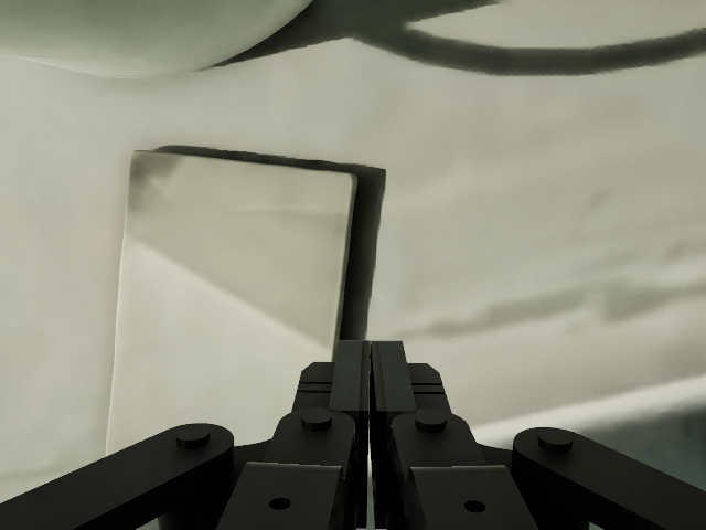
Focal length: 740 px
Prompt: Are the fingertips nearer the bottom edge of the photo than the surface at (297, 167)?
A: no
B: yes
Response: B

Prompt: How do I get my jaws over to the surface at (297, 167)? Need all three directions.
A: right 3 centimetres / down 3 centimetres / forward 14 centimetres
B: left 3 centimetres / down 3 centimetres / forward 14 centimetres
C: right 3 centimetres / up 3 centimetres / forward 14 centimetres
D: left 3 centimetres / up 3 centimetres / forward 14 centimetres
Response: D

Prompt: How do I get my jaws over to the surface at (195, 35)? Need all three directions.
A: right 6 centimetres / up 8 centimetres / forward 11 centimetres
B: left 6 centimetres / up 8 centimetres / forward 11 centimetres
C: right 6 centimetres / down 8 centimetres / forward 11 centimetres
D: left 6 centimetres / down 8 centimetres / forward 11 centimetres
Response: B

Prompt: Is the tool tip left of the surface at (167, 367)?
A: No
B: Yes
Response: A

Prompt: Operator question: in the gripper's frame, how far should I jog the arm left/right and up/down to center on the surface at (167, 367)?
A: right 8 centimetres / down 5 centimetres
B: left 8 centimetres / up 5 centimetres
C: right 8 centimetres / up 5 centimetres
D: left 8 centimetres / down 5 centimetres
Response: D

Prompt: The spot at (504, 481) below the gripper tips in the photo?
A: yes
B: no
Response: A

